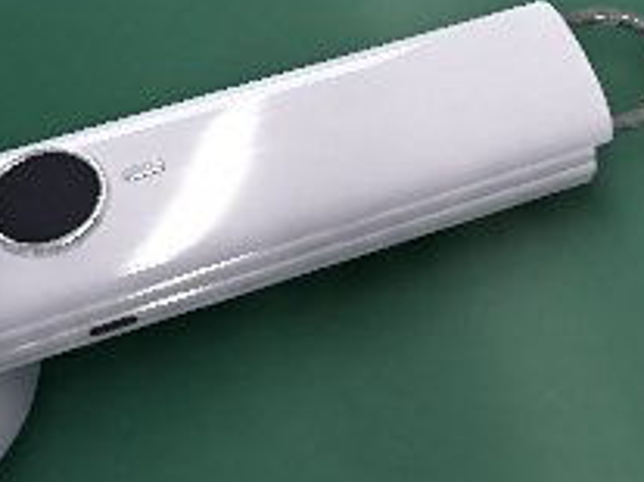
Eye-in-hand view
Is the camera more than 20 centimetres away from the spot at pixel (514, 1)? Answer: yes
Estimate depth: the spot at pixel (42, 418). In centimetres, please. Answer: 23.5 centimetres
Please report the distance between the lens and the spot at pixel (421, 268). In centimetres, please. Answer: 23.0 centimetres
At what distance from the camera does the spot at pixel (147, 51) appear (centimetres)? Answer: 27.4 centimetres
